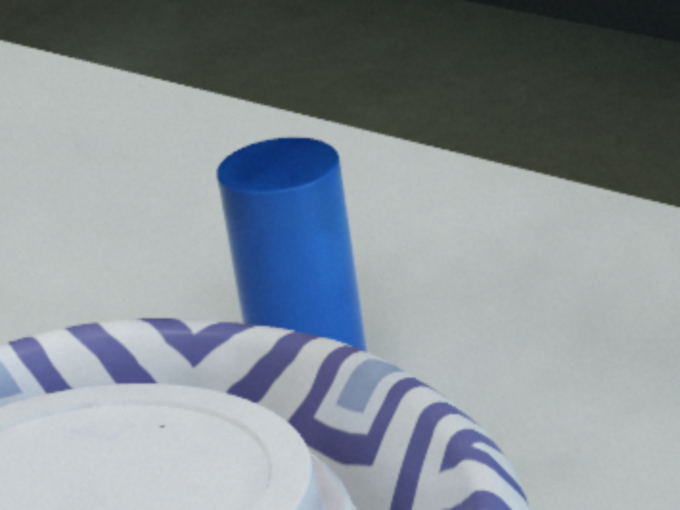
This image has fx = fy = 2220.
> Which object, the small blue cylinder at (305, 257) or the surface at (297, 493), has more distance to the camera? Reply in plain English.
The small blue cylinder at (305, 257) is farther.
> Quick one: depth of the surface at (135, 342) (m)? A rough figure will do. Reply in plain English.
The camera is 0.45 metres from the surface at (135, 342).
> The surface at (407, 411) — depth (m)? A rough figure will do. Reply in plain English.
Estimated at 0.41 metres.
